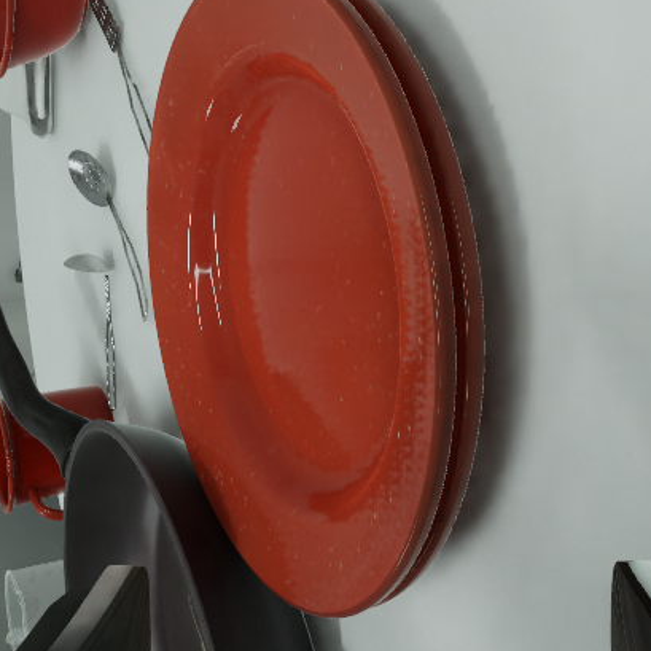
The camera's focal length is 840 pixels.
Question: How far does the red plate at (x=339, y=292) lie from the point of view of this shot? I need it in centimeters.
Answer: 32.1 cm

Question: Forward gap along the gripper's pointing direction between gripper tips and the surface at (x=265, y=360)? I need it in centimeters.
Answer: 21.9 cm

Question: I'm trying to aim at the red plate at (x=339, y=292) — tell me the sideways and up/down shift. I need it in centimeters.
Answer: Left 1.9 cm, up 3.1 cm

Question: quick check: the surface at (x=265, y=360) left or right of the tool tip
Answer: Left

